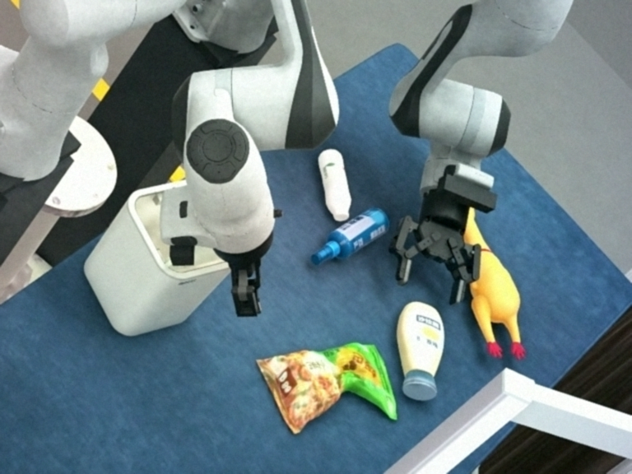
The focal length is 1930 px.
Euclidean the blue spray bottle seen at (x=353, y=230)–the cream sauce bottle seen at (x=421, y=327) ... 0.2 m
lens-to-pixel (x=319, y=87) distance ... 2.1 m
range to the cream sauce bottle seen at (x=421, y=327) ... 2.9 m
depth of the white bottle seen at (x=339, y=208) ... 3.0 m
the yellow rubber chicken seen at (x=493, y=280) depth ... 3.0 m
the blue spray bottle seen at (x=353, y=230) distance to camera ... 2.9 m
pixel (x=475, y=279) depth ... 2.9 m
